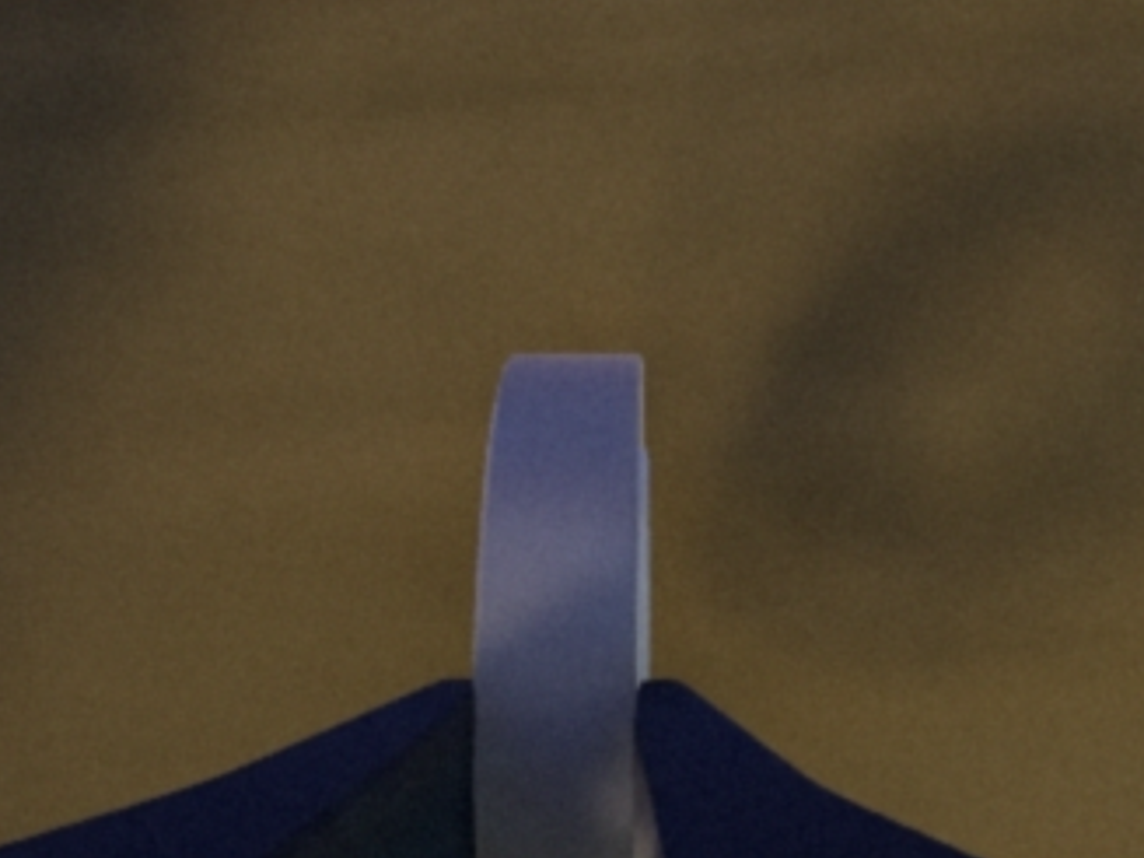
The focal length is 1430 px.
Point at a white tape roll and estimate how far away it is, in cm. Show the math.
Location: (585, 551)
Endpoints: (473, 668), (647, 668)
Size in the image = 647 - 473 = 174 px
True size ≈ 1.1 cm
Depth = focal length * true size / size in the image = 1430 * 1.1 / 174 = 9.0 cm
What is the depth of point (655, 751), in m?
0.066
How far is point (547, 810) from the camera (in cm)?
8.6
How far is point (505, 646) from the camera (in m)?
0.087
